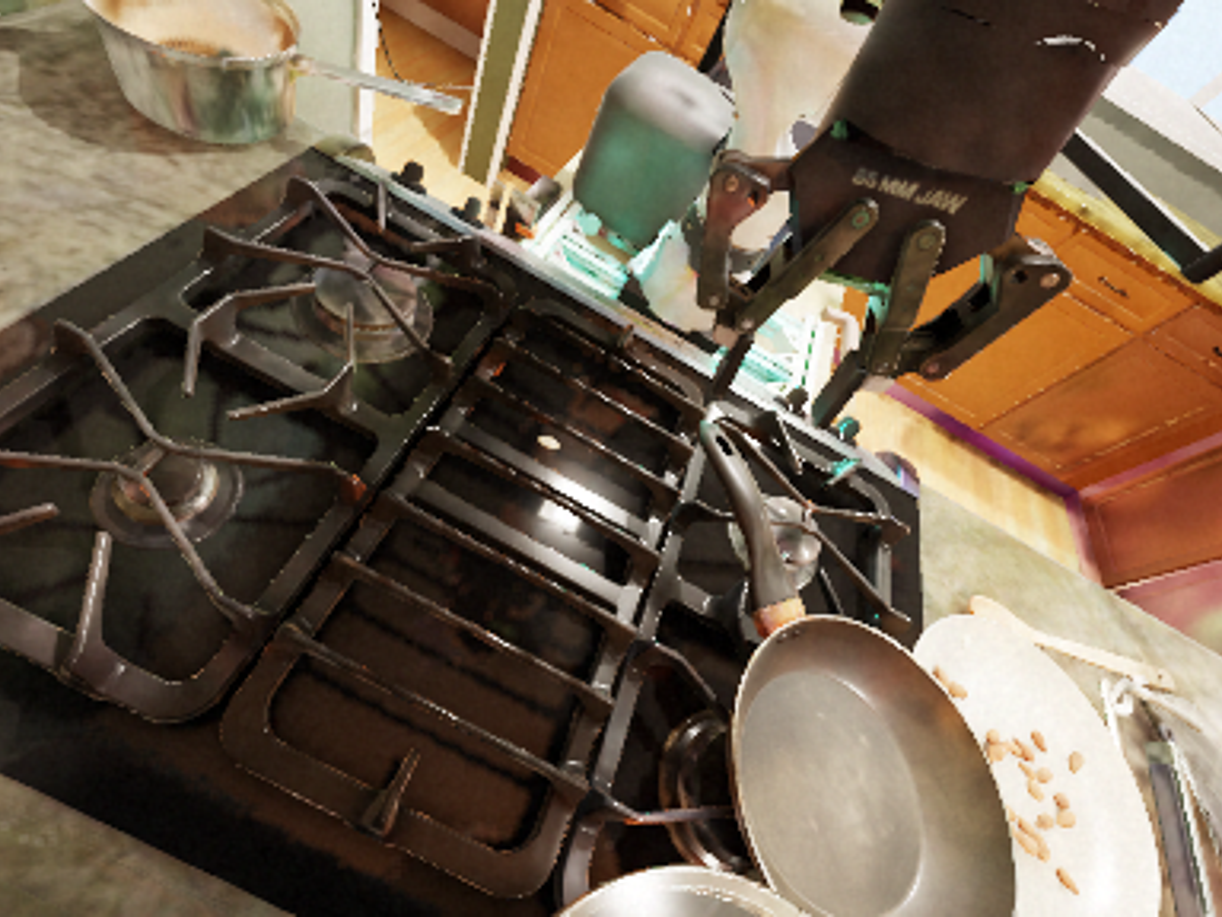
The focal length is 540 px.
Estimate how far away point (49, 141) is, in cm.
48.7
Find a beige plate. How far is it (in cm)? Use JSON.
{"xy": [1026, 686], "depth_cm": 53.5}
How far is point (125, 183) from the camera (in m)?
0.492
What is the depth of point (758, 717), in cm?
36.5
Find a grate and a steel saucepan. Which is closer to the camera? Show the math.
Grate: at (564, 794), depth ≈ 32.6 cm
Steel saucepan: at (205, 84), depth ≈ 49.8 cm
Comparison: 32.6 < 49.8
Closer: grate
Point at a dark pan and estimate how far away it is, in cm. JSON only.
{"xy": [832, 803], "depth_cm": 35.2}
